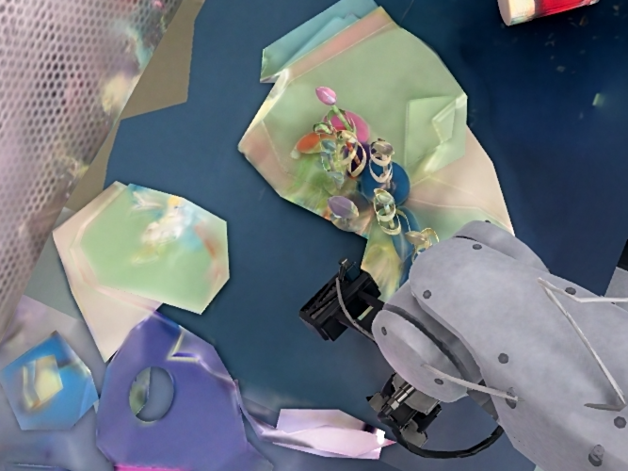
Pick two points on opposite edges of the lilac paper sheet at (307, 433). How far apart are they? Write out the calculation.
Real span ≈ 4.1 cm
Opposite edges: (303, 451), (315, 409)
Span in pixels = sqrt((315 - 303)^2 + (451 - 409)^2) = 44 px
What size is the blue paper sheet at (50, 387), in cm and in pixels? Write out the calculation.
Real span ≈ 9.2 cm
Opposite edges: (15, 414), (84, 363)
Span in pixels = sqrt((84 - 15)^2 + (414 - 363)^2) = 86 px
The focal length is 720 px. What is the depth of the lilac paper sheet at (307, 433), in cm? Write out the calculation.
Depth = focal length * real span / span in pixels = 720 * 4.1 / 44 = 67.1 cm
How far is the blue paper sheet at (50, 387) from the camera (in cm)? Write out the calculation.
Depth = focal length * real span / span in pixels = 720 * 9.2 / 86 = 77.0 cm
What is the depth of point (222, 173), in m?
0.816
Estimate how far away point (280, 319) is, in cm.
75.3
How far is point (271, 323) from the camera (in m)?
0.754
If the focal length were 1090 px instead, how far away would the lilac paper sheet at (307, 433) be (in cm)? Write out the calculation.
Depth = focal length * real span / span in pixels = 1090 * 4.1 / 44 = 101.6 cm
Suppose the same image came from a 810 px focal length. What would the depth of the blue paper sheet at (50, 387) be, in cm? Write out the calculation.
Depth = focal length * real span / span in pixels = 810 * 9.2 / 86 = 86.7 cm
